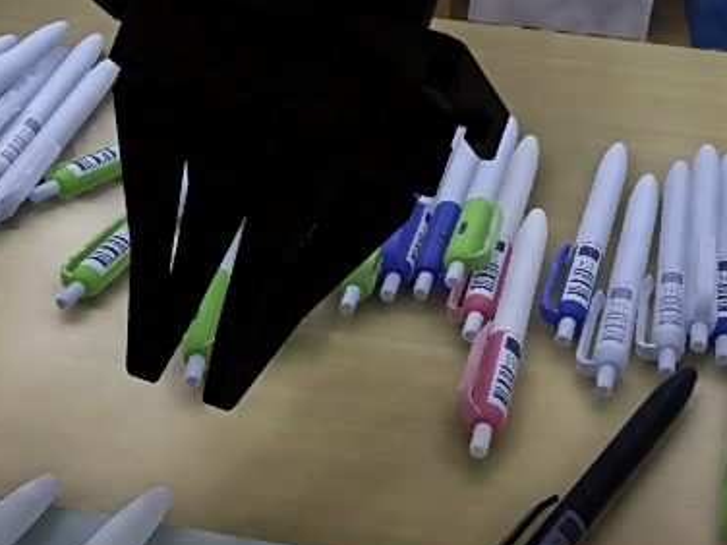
(1) Which one's further back, the spot at pixel x=35, y=493 or the spot at pixel x=41, y=159?
Solution: Probably the spot at pixel x=41, y=159.
(2) The spot at pixel x=41, y=159 is how far from the spot at pixel x=629, y=290?
Solution: About 21.1 cm apart.
(3) Work out how far the spot at pixel x=200, y=136 is from the camera's viewpoint.
Solution: It's about 40.0 cm away.
(4) Say the depth of the spot at pixel x=302, y=130.
Solution: The camera is 37.1 cm from the spot at pixel x=302, y=130.
(5) So which is further, the spot at pixel x=629, y=290 or the spot at pixel x=115, y=536?
Solution: That's the spot at pixel x=629, y=290.
(6) Quick one: depth of the spot at pixel x=689, y=213?
Solution: About 56.1 cm from the camera.
(7) Give an estimate of the distance between the spot at pixel x=200, y=136 and the spot at pixel x=35, y=493.
Solution: 10.1 cm
(8) Measure the spot at pixel x=689, y=213 to the spot at pixel x=302, y=130, straight line.
Solution: Looks like 23.1 cm.
